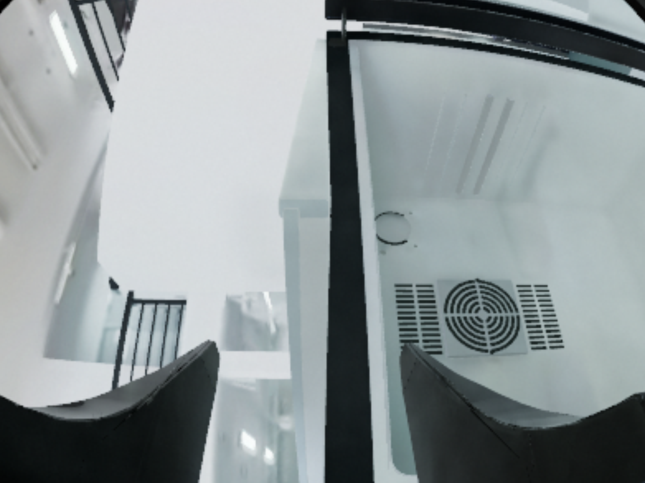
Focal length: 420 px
The range from the camera to point column 459, row 45 is 15 inches.
The depth of point column 520, row 112 is 17 inches.
Point column 409, row 328 lies at roughly 17 inches from the camera.
Seen from the camera, of point column 480, row 164 and point column 413, row 371 the further one is point column 480, row 164.
Judging by eye, point column 606, row 17 is 15 inches from the camera.
The camera depth at point column 436, row 309 is 18 inches.
